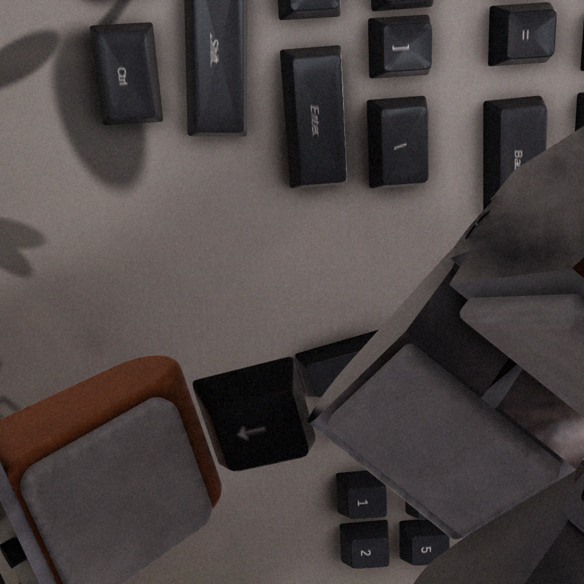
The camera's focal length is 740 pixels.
### Could you tell me how far apart the spot at pixel <82, 44> and the keycap @ <314, 140> really are?
approximately 7.2 cm

### What distance is the keycap @ <314, 140> from the camera at?
approximately 21.9 cm

### For this image, determine the depth of the spot at pixel <121, 12>.
approximately 21.1 cm

### Do you think the spot at pixel <500, 467> or the spot at pixel <82, 44> is closer to the camera?
the spot at pixel <500, 467>

### Tell me whether the spot at pixel <24, 170> is closer to the camera than the spot at pixel <446, 388>. Write 1 for yes and 0 for no.
0

